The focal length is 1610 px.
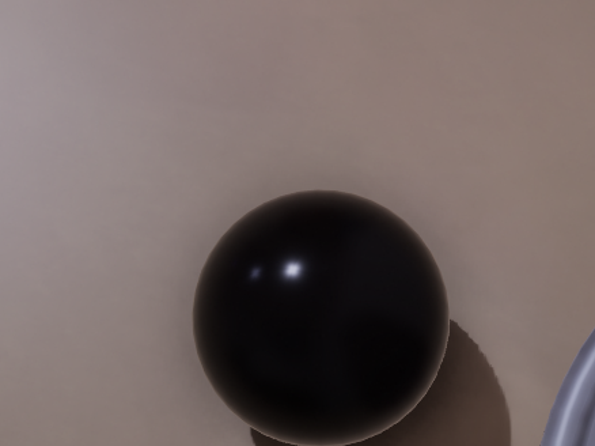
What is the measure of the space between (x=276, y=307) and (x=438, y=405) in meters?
0.055

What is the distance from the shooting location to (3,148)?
344 mm

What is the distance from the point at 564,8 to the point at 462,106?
3.2 cm

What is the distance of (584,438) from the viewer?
0.197 m

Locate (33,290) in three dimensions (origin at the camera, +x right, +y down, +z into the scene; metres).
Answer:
(-0.055, 0.014, 0.332)

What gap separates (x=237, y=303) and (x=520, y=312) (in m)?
0.069

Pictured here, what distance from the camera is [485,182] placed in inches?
13.14

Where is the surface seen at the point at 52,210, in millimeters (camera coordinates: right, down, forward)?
(-52, -3, 338)

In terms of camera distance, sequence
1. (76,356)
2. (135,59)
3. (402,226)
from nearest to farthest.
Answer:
(402,226), (76,356), (135,59)

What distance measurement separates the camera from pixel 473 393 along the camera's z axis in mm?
318

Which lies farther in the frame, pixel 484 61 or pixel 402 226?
pixel 484 61

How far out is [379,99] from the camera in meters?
0.342

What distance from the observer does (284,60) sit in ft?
1.138

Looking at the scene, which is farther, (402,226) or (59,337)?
(59,337)

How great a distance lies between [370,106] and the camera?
342 mm

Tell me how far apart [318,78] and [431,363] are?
3.21 inches

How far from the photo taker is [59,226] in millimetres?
337

